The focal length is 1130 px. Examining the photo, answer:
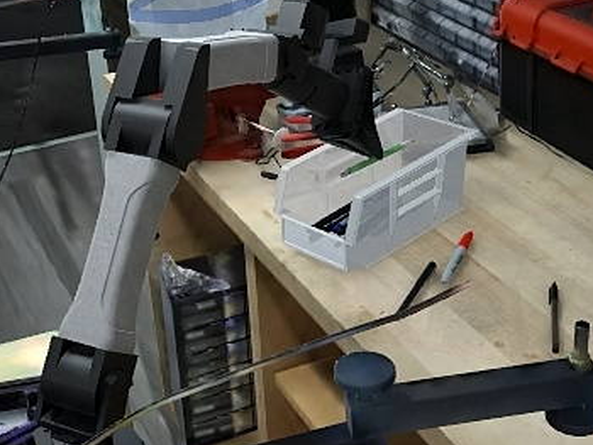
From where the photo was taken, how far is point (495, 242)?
157.6cm

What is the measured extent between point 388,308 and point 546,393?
2.576 ft

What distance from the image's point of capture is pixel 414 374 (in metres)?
1.320

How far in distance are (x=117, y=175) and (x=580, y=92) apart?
2.826 feet

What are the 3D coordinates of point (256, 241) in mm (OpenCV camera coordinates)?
(-57, 26, 1629)

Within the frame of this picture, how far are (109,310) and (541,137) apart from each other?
3.180 feet

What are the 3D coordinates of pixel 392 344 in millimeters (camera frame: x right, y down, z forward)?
(114, 145, 1374)

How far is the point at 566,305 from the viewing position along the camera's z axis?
143.2 cm

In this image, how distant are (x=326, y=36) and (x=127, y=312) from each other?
1.715 feet

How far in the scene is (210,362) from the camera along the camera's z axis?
7.749 ft

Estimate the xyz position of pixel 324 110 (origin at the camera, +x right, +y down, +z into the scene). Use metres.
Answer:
(0.036, -0.144, 1.453)

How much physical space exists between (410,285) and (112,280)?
49.6 cm

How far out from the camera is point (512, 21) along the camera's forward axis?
1.839 meters

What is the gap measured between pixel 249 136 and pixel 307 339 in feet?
1.131

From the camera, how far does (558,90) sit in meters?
1.777

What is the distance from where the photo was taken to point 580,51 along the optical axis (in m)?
1.698

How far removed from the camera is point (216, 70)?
121.0 cm

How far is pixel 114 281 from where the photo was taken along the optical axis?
1119 millimetres
